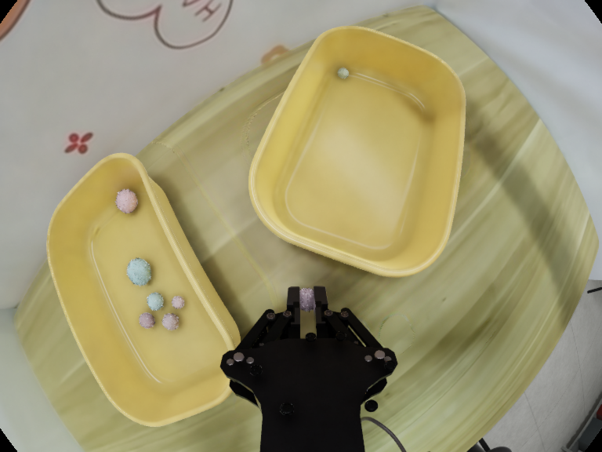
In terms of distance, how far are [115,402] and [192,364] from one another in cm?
9.8

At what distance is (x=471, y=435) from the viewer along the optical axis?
19.9cm

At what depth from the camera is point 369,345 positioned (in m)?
0.123

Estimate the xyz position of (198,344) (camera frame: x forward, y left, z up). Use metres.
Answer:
(0.222, 0.105, -0.122)

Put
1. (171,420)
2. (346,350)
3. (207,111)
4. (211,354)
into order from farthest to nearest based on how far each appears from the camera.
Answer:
(207,111)
(211,354)
(171,420)
(346,350)

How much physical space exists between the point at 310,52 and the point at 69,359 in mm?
502

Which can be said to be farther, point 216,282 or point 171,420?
point 216,282

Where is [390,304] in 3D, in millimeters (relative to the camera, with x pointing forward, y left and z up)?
(231, -90, -78)

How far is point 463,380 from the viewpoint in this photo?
0.704ft

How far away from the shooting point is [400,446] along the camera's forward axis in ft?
0.408

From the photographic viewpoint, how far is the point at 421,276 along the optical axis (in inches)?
9.25

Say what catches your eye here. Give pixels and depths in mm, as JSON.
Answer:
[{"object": "yellow bin", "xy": [391, 180], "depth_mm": 248}, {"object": "pink pom pom", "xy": [125, 198], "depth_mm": 223}, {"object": "large light blue pom pom", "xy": [140, 268], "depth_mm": 212}]

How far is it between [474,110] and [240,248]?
0.359 m

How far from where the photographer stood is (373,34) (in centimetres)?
21.2

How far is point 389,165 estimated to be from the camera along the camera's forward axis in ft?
0.822

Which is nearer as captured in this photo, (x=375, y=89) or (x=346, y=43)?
(x=346, y=43)

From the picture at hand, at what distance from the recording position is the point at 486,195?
24.9 centimetres

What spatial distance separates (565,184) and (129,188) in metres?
0.657
